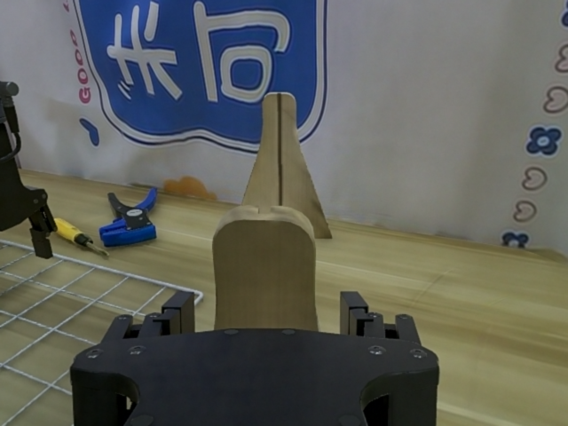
Where does the point at [288, 107] lie vertically with respect to the gripper's line of approach, according to the wrist camera (cm)?
14.0 centimeters up
Do the fingers need to come up or go down in the wrist cam's view to aim at the point at [33, 314]?
down
Along the direction of approach, how far does the white wire grid panel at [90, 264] lie ahead of the tips (cm)?
30.6 centimeters
right of the claw: the yellow handled screwdriver?
no
In image terms, is the point at [288, 107] left of the end effector?
no
Across and up/down, how far is the point at [561, 421] from where the TCP is pointing (cm)?
20.5 centimeters to the right and 11.6 centimeters down
how far forward along the tool axis is the point at [33, 314] relative to the finger tips
Use cm.
22.6 centimeters
Is the yellow handled screwdriver beyond where the jaws end up after a 10 centimeters advance along their pointing direction?
yes
